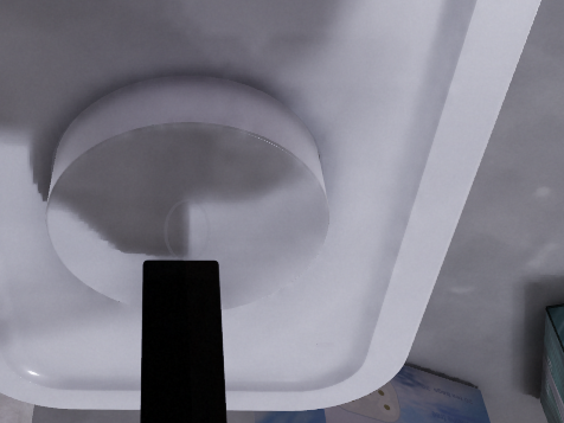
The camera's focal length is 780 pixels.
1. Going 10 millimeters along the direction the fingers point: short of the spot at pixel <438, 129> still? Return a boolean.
true
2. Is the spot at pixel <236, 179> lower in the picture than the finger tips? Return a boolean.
False.
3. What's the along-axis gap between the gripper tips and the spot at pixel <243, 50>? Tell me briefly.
About 26 millimeters.
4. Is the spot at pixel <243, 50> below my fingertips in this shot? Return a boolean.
False.
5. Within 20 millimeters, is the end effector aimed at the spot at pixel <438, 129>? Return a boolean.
false
